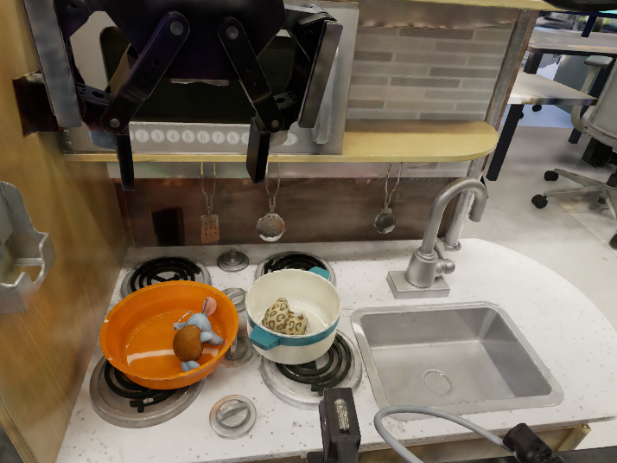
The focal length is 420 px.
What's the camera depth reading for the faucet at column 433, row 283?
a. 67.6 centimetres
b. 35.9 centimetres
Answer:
a
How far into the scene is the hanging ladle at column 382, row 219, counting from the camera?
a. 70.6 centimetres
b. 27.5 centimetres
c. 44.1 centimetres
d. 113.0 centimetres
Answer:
a
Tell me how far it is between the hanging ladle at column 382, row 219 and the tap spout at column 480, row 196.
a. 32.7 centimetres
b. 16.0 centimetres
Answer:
b
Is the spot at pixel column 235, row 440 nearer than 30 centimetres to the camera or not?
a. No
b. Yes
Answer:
a
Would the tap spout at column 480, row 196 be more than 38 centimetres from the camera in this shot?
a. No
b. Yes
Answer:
b
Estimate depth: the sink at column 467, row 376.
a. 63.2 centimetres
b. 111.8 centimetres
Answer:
a
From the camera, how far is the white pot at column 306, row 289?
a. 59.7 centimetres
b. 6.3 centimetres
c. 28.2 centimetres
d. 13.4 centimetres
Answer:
a
